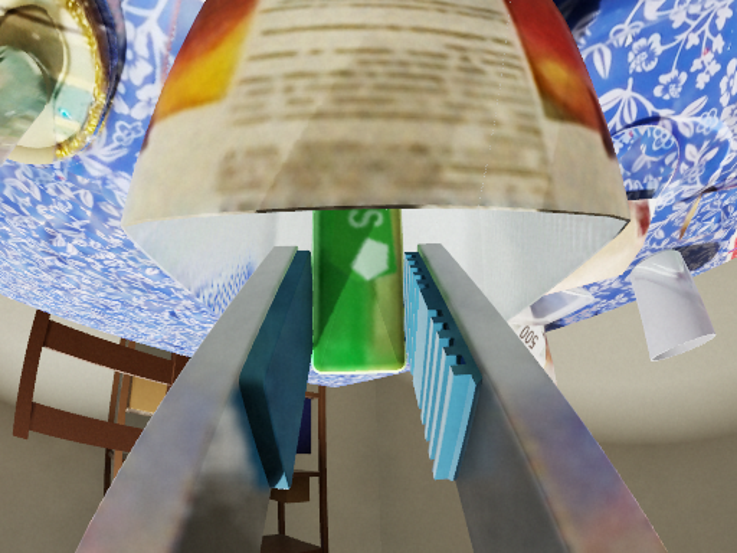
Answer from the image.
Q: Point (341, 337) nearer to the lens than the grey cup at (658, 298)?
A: Yep
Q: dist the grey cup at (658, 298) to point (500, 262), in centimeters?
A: Somewhere around 26.7 cm.
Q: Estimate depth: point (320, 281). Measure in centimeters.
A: Estimated at 8.1 cm.
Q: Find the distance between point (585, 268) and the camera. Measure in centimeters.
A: The camera is 19.7 cm from point (585, 268).
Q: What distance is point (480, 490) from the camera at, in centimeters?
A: It's roughly 3.5 cm from the lens.
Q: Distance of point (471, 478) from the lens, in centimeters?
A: 3.9 cm.
